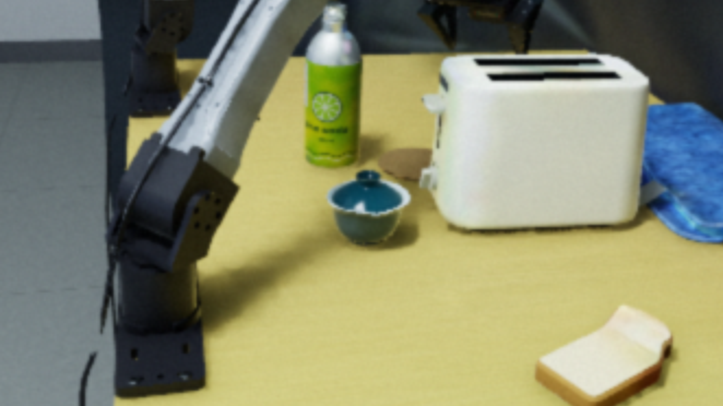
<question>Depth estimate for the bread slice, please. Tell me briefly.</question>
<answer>I'd say 751 millimetres.</answer>
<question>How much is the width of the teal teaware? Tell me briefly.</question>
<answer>About 67 millimetres, judging by the image.</answer>
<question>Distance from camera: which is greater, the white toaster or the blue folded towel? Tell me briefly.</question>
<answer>It's the blue folded towel.</answer>
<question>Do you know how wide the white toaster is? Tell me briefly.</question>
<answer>228 millimetres or so.</answer>
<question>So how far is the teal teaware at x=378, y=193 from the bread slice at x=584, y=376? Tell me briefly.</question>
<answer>Best guess: 304 millimetres.</answer>
